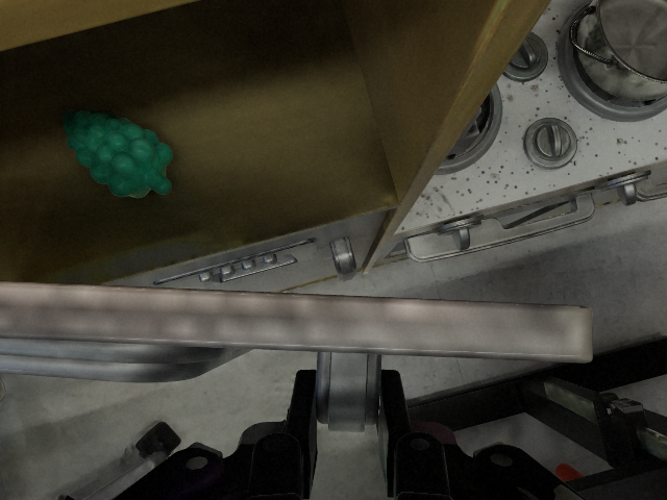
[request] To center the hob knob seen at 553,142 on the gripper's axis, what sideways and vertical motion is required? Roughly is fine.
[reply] Move the gripper 20 cm to the right and 6 cm up.
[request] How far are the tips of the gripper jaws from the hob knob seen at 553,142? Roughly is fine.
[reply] 41 cm, roughly.
